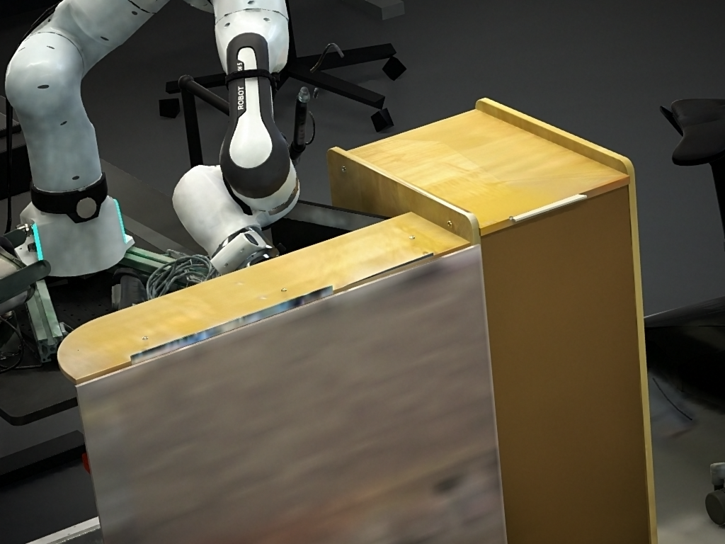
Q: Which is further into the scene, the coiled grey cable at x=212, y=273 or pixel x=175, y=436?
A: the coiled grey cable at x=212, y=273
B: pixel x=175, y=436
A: A
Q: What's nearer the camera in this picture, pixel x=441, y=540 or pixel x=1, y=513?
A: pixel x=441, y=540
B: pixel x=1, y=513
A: A
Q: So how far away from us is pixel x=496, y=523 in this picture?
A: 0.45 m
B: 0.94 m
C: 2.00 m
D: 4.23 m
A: D
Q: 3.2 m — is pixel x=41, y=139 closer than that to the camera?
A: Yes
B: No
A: B
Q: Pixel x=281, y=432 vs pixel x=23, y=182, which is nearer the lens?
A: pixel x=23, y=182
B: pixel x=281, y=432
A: B
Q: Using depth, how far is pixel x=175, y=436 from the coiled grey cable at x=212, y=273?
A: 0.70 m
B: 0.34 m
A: A
